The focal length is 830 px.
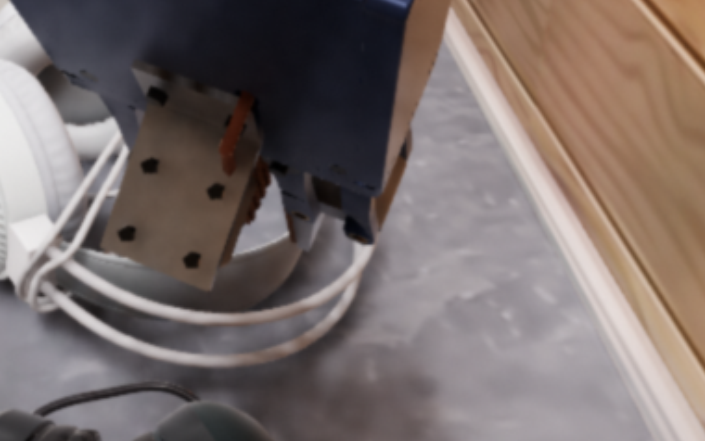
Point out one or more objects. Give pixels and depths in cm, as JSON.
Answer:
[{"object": "white headphones", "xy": [6, 208], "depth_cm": 34.4}]

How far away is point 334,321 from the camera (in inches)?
15.88

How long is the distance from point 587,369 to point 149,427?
21.1 cm

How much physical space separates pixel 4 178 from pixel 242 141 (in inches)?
8.06

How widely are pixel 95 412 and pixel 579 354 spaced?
9.22 inches

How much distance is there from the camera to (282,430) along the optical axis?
0.376 metres

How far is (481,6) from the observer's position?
64.3 centimetres

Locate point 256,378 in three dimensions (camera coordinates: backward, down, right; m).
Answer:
(-0.391, 0.074, -0.045)

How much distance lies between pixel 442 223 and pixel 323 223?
0.220 ft

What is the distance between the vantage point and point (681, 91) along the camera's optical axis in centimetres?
43.1

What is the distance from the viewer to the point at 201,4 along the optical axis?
0.129m

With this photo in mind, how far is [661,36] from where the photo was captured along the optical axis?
43.8cm

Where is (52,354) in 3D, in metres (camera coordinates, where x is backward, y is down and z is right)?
(-0.386, 0.063, -0.141)

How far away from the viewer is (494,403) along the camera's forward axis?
1.310 ft

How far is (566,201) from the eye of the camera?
56.4 cm
